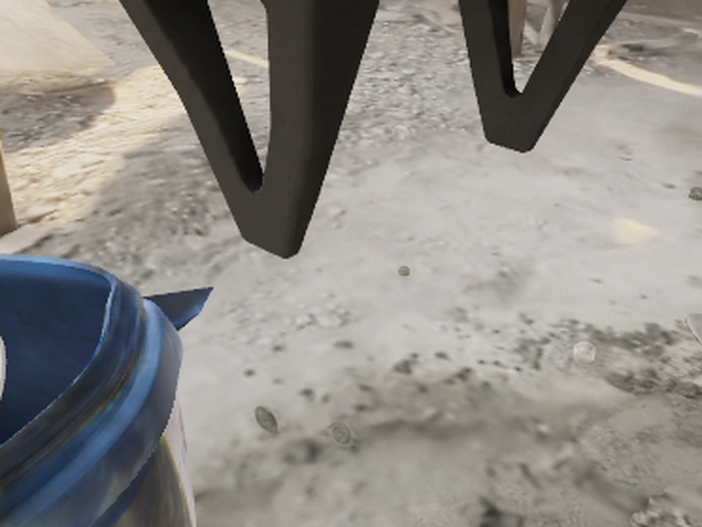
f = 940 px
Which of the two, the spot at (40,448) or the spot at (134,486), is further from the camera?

the spot at (134,486)

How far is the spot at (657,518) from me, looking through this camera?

approximately 23.5 inches

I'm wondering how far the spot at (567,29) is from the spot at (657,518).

approximately 17.6 inches

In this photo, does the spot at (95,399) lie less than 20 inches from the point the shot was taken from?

yes

